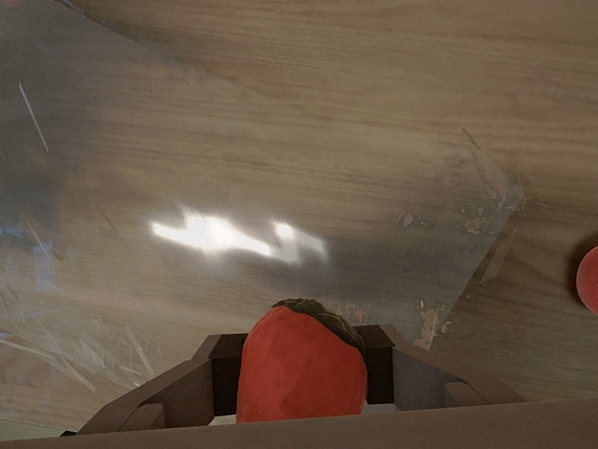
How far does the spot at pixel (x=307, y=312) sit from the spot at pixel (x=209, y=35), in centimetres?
20.7
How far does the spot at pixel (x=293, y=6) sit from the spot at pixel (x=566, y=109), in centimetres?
21.6
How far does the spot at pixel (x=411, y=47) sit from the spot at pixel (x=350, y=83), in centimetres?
5.1
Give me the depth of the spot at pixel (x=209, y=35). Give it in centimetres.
16.6
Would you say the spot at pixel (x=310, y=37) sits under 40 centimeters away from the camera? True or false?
True.
